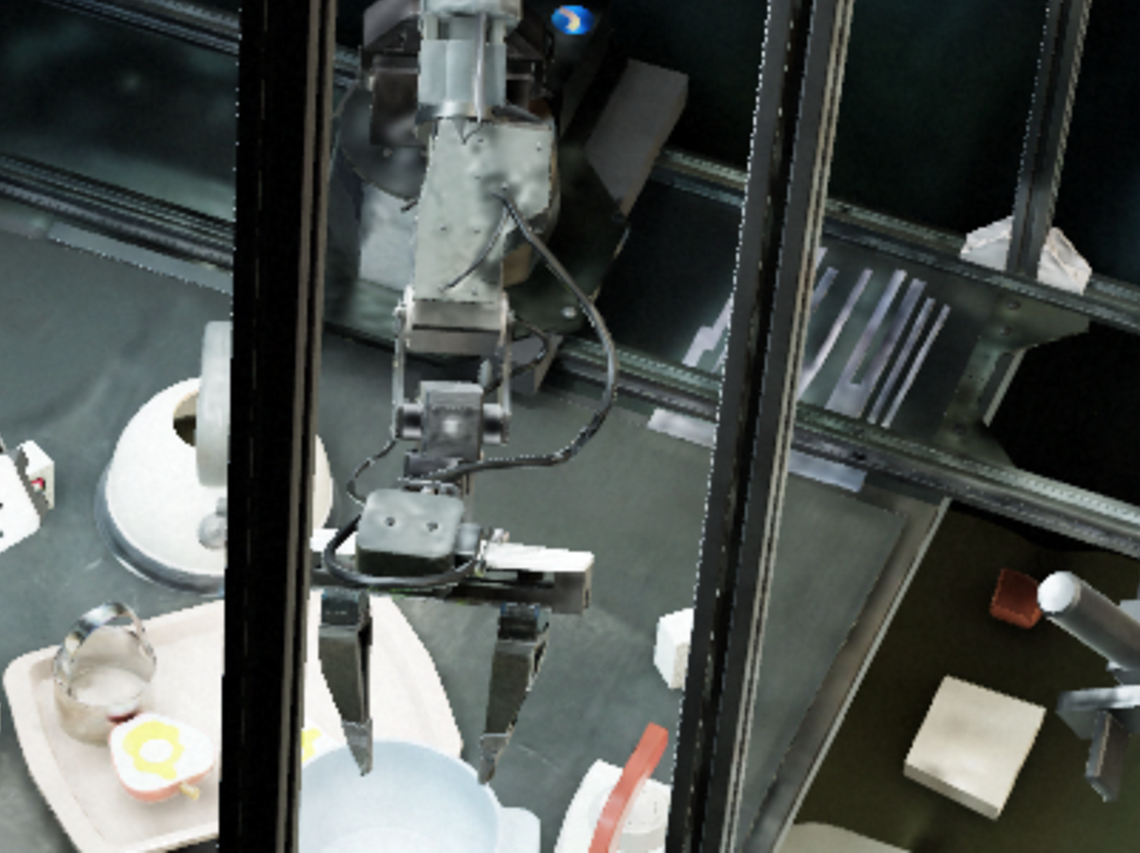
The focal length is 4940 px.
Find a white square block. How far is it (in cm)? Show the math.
Position in the image: (956, 760)
Opposite edges: (924, 719), (1020, 764)
Size in the image = sqrt((1020 - 924)**2 + (764 - 719)**2) = 106 px
True size ~ 6.5 cm
Depth = focal length * true size / size in the image = 4940 * 6.5 / 106 = 302.9 cm
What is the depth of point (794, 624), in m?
2.722
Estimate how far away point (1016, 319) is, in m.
2.897
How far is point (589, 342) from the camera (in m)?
2.842
